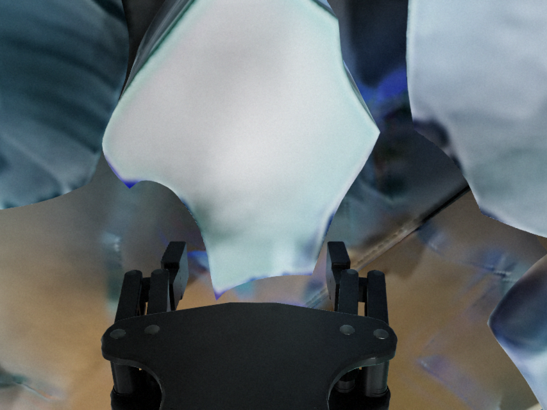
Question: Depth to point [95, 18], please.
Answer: approx. 207 millimeters

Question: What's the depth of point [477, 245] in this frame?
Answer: approx. 270 millimeters

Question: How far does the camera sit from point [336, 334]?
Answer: approx. 144 millimeters

